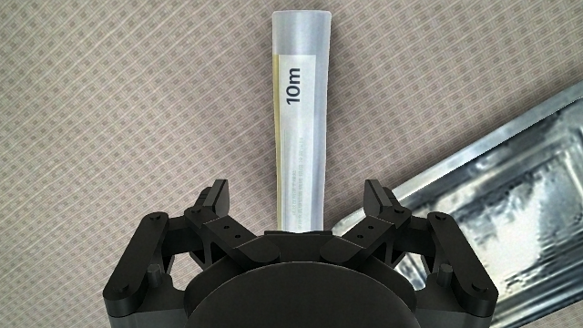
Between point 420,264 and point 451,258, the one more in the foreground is point 451,258.
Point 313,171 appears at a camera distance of 9.3 in.
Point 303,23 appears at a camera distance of 7.8 in.
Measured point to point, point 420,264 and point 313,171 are 5.8 in apart.
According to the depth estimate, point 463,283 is 4.7 in from the camera.
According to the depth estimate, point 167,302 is 4.7 in from the camera.
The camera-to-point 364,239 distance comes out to 5.3 in.
